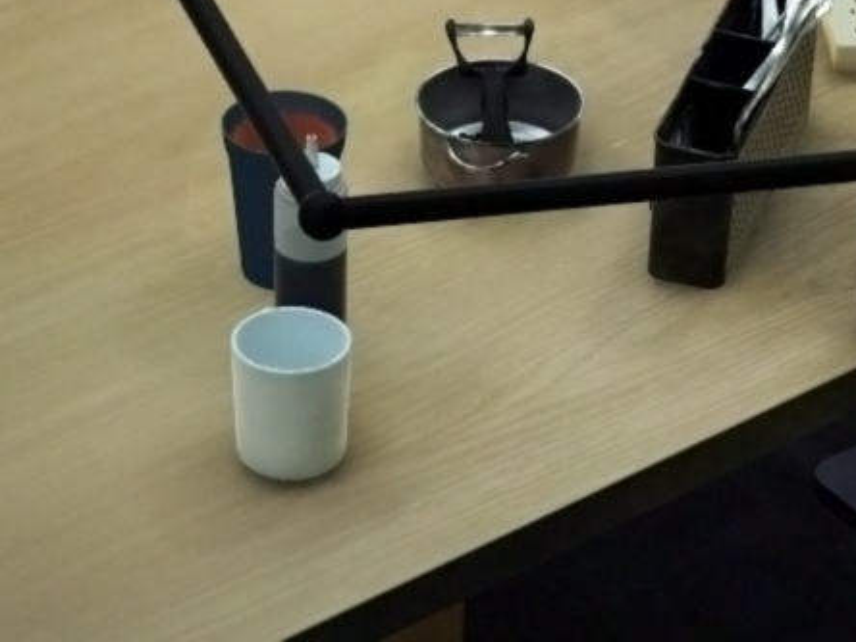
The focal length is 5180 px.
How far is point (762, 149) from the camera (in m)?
3.64
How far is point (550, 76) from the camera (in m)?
3.74
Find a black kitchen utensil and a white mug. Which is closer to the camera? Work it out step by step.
Black kitchen utensil: pixel (494, 78), depth: about 372.4 cm
White mug: pixel (301, 390), depth: about 333.6 cm
Comparison: 333.6 < 372.4
Closer: white mug
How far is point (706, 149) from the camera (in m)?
3.65
